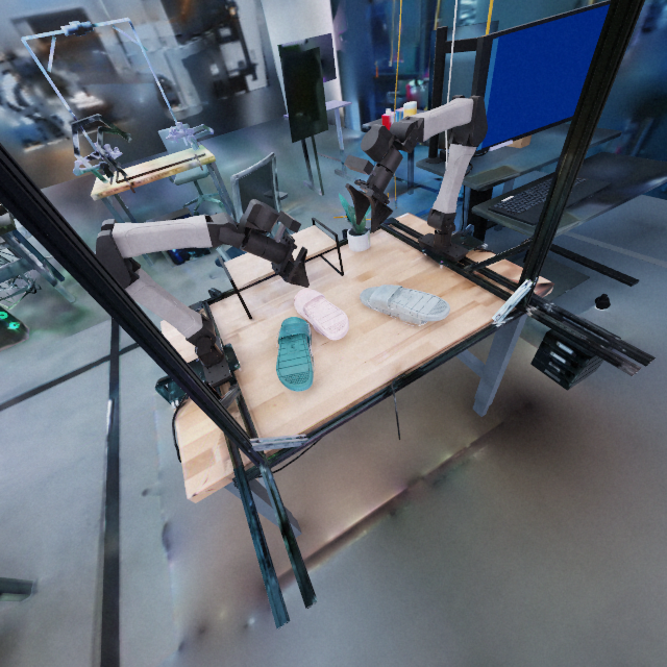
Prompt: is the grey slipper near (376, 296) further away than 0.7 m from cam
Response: yes

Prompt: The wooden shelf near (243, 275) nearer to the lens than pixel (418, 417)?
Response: yes

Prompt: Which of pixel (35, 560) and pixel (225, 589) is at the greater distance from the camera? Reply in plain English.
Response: That would be pixel (35, 560).

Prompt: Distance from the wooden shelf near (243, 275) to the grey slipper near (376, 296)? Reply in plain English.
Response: That's roughly 0.47 m.

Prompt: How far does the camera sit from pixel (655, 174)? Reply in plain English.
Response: It's about 1.19 m away.

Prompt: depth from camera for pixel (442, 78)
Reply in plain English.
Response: Looks like 1.25 m.

